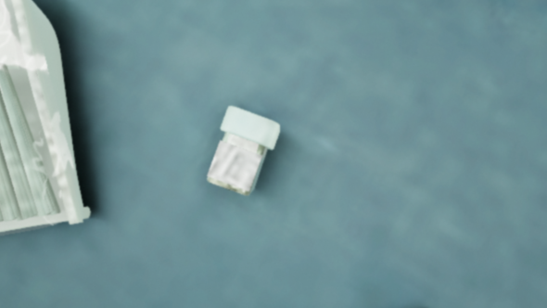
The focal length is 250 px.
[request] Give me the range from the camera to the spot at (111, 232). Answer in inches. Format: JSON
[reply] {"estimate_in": 4.7}
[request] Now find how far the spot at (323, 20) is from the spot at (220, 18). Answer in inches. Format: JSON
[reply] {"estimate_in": 2.1}
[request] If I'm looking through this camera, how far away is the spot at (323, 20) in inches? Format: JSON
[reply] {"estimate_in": 5.2}
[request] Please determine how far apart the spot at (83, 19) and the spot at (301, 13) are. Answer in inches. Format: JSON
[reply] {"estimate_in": 4.5}
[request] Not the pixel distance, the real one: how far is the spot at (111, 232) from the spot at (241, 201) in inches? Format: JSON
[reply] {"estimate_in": 2.5}
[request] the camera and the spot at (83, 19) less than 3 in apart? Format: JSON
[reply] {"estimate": false}
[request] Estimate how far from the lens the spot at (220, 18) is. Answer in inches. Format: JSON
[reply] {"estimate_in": 5.2}
